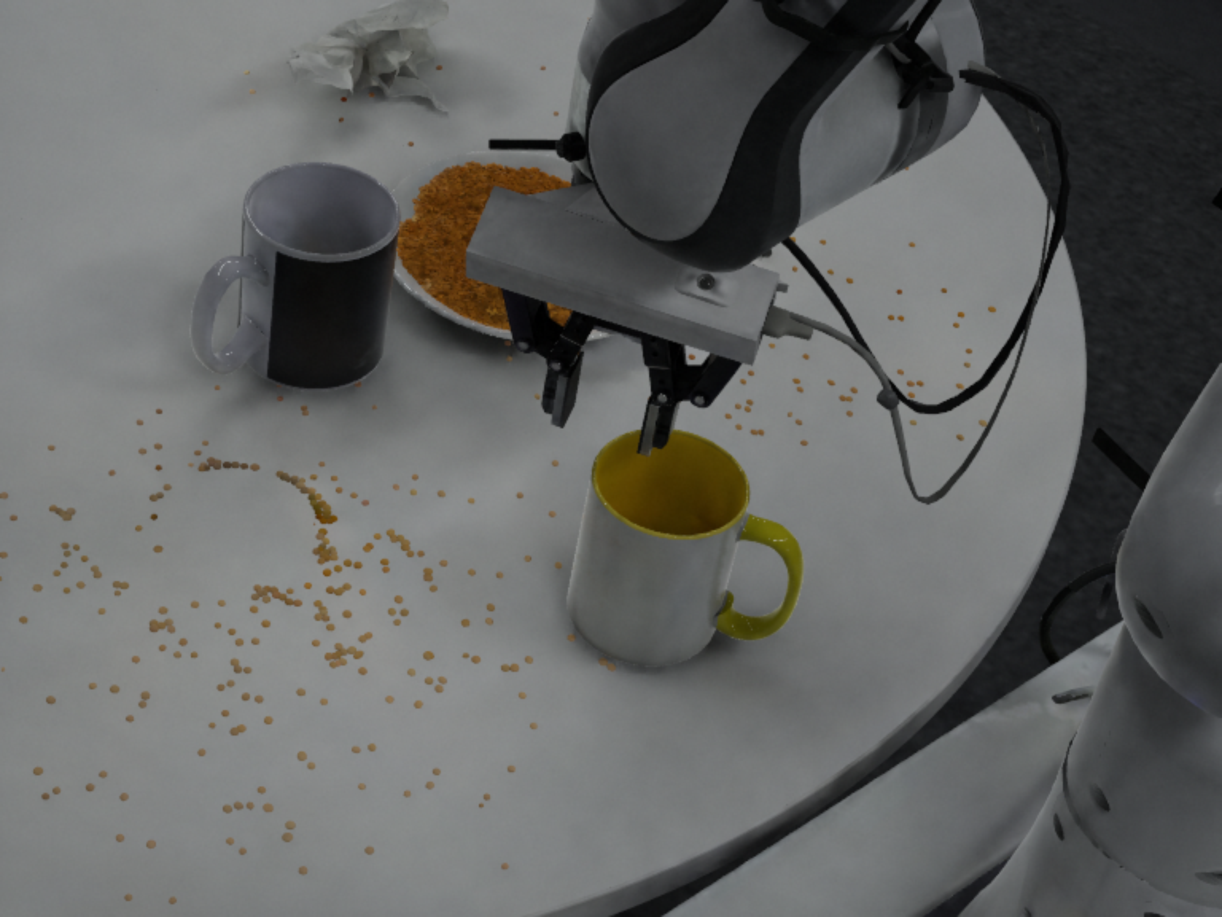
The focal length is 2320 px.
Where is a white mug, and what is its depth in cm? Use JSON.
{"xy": [656, 597], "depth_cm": 118.7}
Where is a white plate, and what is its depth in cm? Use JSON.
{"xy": [560, 171], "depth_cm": 150.9}
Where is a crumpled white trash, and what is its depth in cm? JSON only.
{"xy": [396, 51], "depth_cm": 155.7}
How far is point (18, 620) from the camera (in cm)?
118.5
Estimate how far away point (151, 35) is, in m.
1.580
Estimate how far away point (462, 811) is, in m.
1.138
